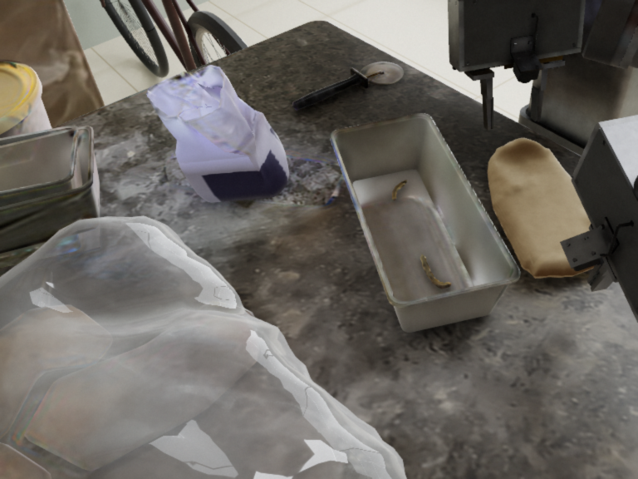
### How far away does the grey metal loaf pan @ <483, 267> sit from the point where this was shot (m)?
around 0.679 m

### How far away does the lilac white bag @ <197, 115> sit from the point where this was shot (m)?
around 0.813 m

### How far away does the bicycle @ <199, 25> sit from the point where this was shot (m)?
around 1.562 m

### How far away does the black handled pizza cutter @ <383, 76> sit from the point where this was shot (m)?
around 1.010 m

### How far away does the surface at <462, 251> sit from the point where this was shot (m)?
around 0.728 m

